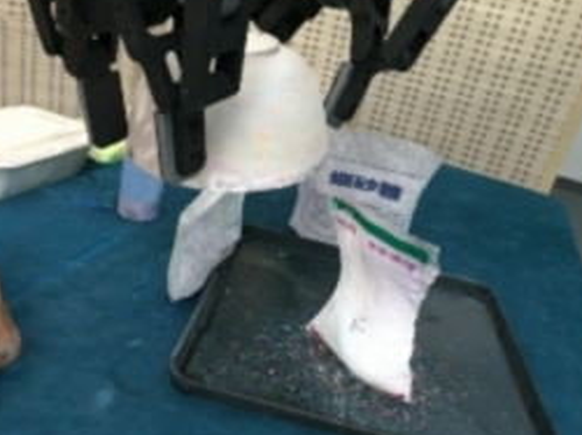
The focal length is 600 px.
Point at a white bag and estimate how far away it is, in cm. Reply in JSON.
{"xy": [219, 233], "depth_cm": 50.5}
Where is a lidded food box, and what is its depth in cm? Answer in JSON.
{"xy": [45, 170], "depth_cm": 66.5}
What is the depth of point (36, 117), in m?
0.712
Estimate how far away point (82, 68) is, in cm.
29.5
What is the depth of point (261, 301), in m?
0.549
